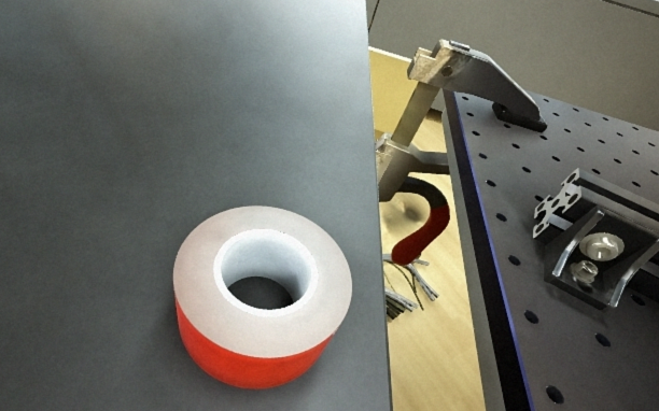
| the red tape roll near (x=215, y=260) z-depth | 9 cm |
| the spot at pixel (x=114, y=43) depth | 22 cm |
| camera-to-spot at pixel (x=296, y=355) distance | 8 cm |
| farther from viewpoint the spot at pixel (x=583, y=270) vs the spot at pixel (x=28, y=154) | the spot at pixel (x=583, y=270) |
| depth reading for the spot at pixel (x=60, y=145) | 14 cm |
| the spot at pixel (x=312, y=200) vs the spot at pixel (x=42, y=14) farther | the spot at pixel (x=42, y=14) |
